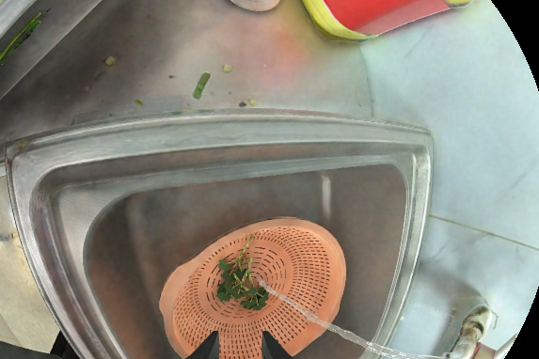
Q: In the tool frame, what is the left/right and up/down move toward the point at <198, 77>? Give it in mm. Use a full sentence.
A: The alignment correction needed for the point at <198, 77> in the end effector's frame is 47 millimetres to the left and 198 millimetres up.
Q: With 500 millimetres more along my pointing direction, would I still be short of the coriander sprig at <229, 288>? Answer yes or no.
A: No
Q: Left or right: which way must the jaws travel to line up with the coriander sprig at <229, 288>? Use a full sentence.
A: With respect to the fingers, the coriander sprig at <229, 288> is located on the left.
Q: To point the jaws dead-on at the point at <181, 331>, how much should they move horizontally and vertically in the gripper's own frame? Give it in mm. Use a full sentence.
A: The sideways and vertical offset from the gripper's axis to the point at <181, 331> is 89 millimetres to the left and 141 millimetres down.
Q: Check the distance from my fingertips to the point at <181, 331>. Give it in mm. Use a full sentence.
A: The point at <181, 331> sits 226 millimetres from the gripper's fingertips.
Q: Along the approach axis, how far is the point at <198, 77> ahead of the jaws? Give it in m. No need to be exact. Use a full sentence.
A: The forward offset of the point at <198, 77> from the gripper's fingertips along the gripper's pointing direction is 0.13 metres.
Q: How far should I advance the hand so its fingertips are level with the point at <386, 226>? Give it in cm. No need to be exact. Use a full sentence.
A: Looking down the gripper's axis, the fingertips are behind the point at <386, 226> by 17 centimetres.
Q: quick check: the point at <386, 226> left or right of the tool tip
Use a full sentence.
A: Horizontally, the point at <386, 226> is offset from the gripper to the right.
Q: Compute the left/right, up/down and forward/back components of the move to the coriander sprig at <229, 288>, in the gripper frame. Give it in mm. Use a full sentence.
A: Using the gripper's own axes, the move from the fingertips to the coriander sprig at <229, 288> is 18 millimetres to the left, 93 millimetres down and 210 millimetres forward.
